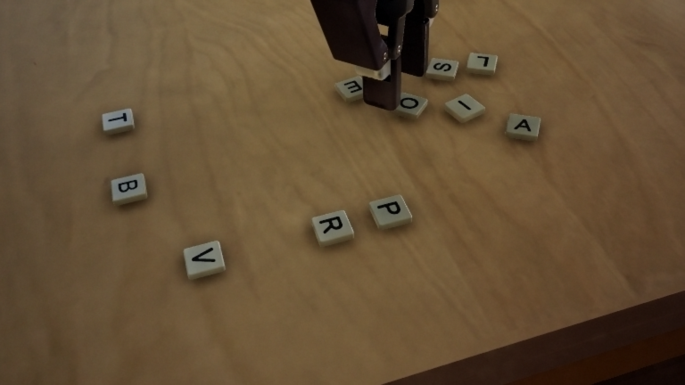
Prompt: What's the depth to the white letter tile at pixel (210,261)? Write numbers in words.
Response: thirty-four centimetres

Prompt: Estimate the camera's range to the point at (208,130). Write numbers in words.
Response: forty-three centimetres

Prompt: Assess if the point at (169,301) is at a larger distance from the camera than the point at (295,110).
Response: no

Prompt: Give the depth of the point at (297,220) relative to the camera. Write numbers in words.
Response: thirty-seven centimetres

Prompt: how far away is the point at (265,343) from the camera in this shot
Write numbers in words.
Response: thirty-one centimetres

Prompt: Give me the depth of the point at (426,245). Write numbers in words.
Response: thirty-five centimetres

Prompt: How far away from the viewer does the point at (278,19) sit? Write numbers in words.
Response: fifty-two centimetres

